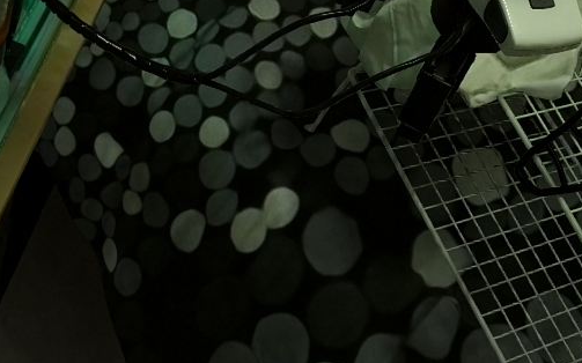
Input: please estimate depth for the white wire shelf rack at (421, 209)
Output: approx. 1.20 m
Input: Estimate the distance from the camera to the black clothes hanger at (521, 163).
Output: approx. 1.01 m
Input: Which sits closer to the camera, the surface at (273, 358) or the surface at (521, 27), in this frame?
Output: the surface at (521, 27)
